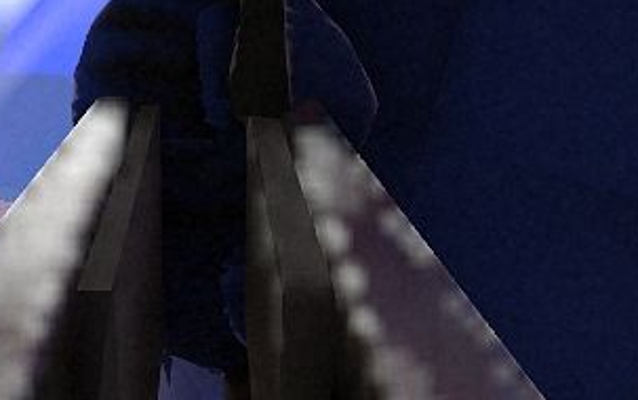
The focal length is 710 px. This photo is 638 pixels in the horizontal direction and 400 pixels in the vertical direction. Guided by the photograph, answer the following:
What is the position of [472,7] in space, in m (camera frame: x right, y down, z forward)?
(0.020, -0.026, 0.096)

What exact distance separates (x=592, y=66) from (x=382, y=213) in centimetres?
5.5

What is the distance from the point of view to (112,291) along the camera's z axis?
0.134 feet

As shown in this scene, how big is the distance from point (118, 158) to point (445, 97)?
0.054m

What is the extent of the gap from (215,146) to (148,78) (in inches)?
0.43

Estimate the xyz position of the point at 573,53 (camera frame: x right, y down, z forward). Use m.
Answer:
(0.031, -0.019, 0.094)

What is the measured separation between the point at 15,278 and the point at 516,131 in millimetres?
75

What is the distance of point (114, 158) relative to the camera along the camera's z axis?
0.194ft

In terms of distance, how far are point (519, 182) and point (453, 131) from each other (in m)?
0.011

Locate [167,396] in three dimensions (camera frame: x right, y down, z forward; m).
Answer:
(-0.026, 0.033, 0.121)

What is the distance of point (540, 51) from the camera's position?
0.095 meters

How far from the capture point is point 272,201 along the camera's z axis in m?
0.053

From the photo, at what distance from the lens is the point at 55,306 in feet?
0.122

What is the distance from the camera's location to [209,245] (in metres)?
0.084

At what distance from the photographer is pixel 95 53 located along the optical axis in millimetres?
76

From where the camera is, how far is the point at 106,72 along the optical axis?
2.96 inches

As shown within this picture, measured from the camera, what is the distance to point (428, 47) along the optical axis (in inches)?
3.82

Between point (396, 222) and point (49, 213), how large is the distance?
2.3cm
